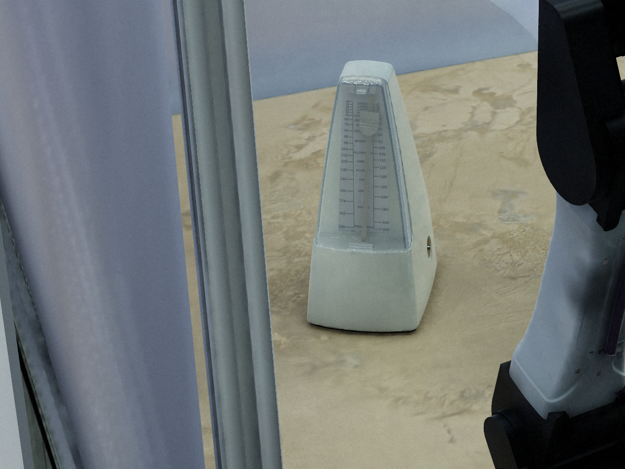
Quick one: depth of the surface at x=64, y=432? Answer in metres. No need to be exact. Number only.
2.0
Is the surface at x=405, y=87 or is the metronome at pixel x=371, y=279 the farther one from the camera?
surface at x=405, y=87
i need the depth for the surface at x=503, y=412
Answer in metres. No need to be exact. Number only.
1.7
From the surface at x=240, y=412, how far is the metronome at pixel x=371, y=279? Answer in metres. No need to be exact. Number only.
0.7
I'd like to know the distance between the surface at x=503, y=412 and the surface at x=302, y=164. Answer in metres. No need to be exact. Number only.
0.6
